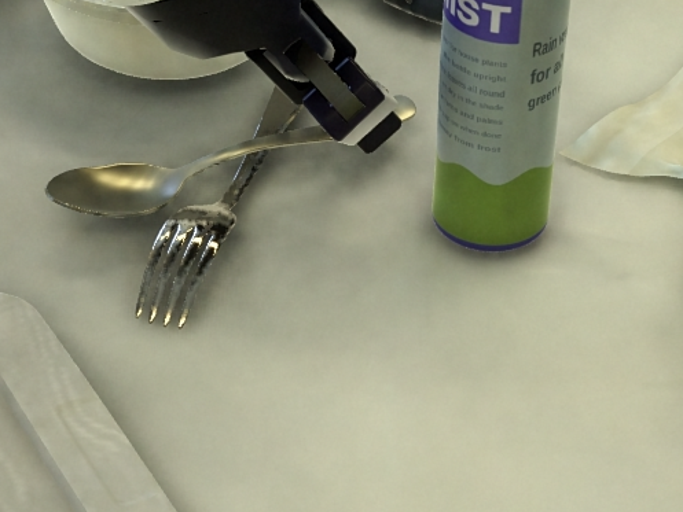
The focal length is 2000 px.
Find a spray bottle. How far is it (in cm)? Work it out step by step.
Location: (494, 106)
Opposite edges: (439, 70), (561, 78)
Size in the image = sqrt((561 - 439)^2 + (78 - 70)^2) = 122 px
Actual size ≈ 5.0 cm
Distance = focal length * actual size / size in the image = 2000 * 5.0 / 122 = 82.0 cm
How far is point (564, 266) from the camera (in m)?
0.849
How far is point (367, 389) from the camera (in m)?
0.784
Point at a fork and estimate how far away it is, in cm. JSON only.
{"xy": [212, 220], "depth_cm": 83.5}
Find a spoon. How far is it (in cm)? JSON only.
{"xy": [136, 195], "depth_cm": 85.7}
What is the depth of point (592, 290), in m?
0.837
